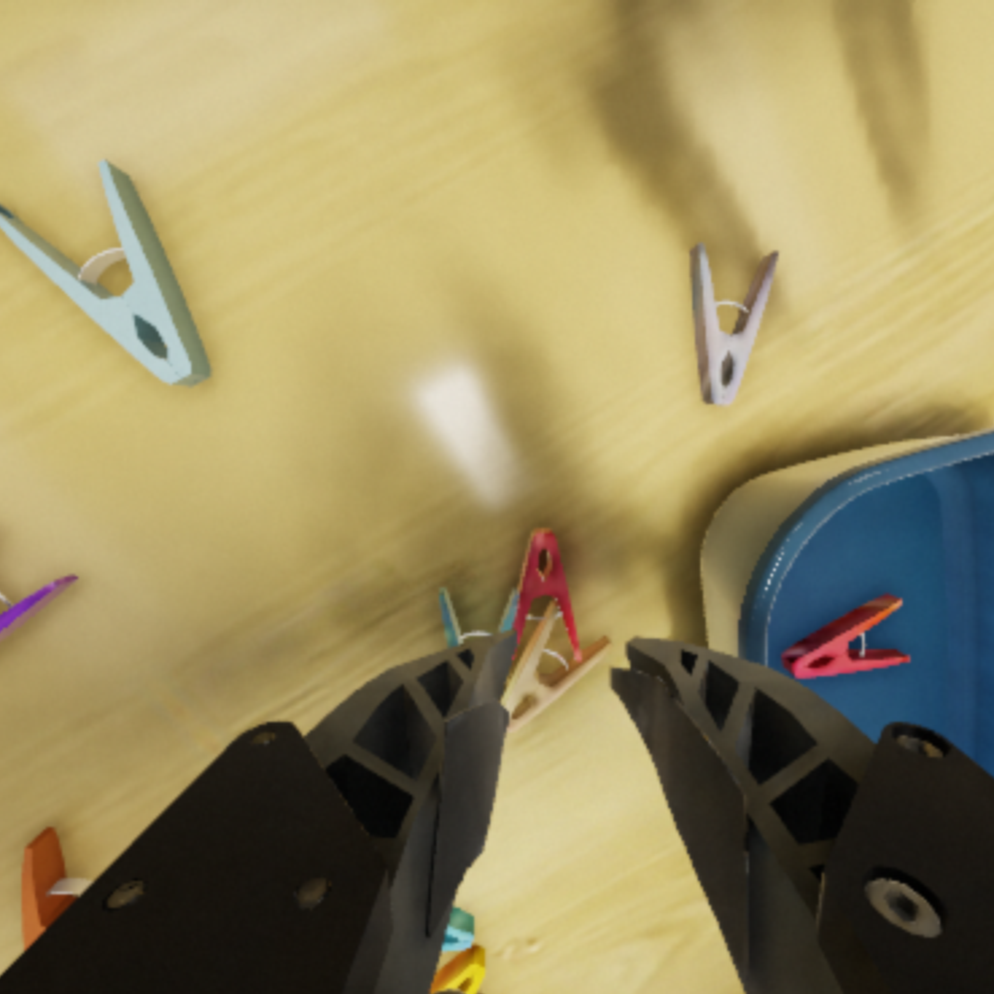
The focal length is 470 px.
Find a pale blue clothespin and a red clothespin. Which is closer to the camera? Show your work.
Pale blue clothespin: pixel (157, 343), depth ≈ 14.9 cm
Red clothespin: pixel (814, 658), depth ≈ 19.8 cm
Compare the depths: 14.9 < 19.8
Closer to the camera: pale blue clothespin
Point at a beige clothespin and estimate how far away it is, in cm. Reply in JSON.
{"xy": [529, 701], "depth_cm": 19.1}
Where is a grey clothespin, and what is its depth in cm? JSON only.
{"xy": [709, 340], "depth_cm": 16.7}
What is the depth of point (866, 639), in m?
0.212
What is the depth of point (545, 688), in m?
0.186
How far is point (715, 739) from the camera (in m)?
0.067
